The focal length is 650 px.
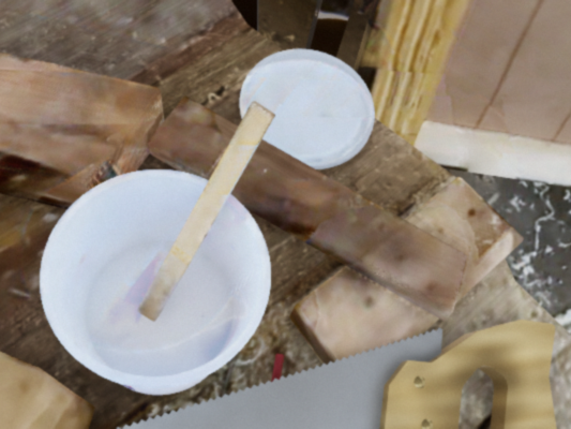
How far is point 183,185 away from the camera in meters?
0.379

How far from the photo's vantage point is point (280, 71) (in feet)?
1.805

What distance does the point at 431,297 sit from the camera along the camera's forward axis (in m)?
0.431

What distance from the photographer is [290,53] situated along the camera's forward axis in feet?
1.824

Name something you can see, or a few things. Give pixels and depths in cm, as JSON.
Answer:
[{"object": "light wooden stirring stick", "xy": [180, 260], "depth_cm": 38.9}, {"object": "brown wooden board", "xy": [292, 190], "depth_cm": 45.8}]

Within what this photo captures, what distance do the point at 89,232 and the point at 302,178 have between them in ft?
0.511

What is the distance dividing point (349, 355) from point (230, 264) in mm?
98

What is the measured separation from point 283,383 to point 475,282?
0.157 meters

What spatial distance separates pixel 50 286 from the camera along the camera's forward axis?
0.339 meters

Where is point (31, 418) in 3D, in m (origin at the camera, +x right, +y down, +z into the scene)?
(-0.148, 0.119, 0.374)

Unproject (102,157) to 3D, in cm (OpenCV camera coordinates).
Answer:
(-12.4, -3.9, 43.6)

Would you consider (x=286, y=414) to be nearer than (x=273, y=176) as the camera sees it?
Yes

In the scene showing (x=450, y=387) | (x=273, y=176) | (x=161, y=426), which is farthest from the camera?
(x=273, y=176)

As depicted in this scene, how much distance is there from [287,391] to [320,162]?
187mm

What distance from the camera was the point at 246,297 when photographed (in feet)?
1.281

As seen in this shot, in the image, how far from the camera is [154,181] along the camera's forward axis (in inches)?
14.84

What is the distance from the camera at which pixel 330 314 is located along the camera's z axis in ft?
1.447

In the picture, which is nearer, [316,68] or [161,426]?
[161,426]
